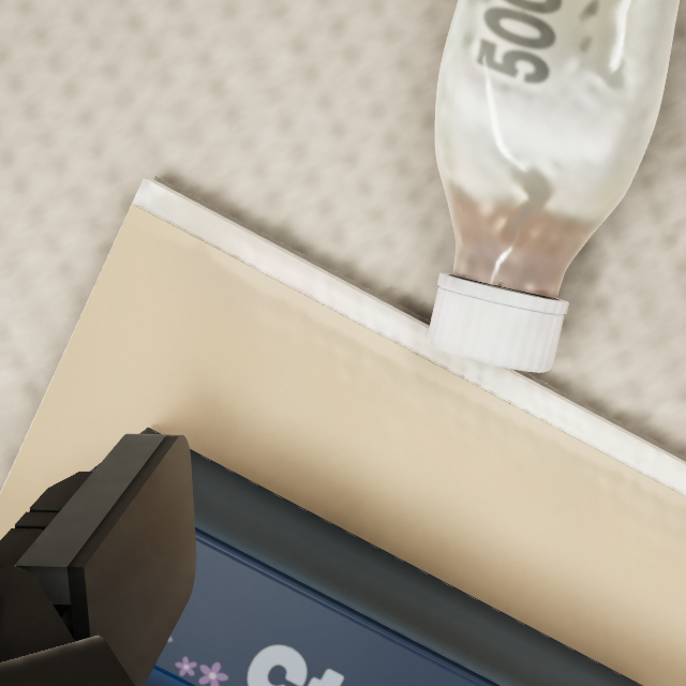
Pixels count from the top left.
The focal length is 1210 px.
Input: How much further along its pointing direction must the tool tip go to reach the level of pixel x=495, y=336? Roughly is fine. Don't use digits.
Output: five inches
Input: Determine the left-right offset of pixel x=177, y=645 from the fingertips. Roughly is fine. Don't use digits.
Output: left by three inches
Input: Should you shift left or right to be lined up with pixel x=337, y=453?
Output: left
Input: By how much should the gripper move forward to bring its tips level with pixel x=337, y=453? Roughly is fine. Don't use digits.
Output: five inches
